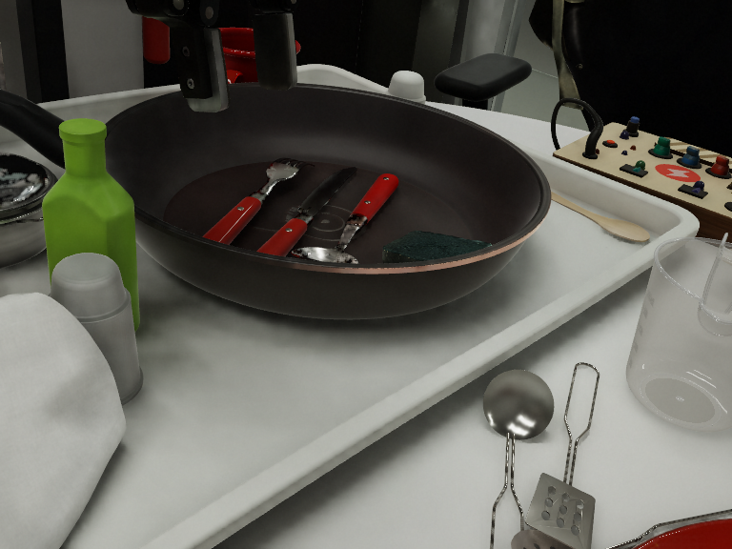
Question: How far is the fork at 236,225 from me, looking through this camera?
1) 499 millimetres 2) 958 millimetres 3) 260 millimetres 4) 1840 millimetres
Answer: 1) 499 millimetres

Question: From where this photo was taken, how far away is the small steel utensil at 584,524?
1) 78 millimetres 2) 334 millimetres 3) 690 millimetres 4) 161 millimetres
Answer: 2) 334 millimetres

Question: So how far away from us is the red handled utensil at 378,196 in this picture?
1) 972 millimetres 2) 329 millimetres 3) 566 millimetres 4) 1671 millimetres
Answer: 3) 566 millimetres

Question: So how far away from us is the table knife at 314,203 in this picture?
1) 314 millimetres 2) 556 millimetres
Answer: 2) 556 millimetres

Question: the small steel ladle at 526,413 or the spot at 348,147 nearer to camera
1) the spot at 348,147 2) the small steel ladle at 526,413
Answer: 2) the small steel ladle at 526,413

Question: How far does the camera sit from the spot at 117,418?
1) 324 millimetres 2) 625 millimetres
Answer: 1) 324 millimetres

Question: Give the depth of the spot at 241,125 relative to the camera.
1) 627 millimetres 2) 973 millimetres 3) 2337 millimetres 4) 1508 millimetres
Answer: 1) 627 millimetres

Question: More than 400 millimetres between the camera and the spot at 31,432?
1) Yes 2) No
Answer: 2) No

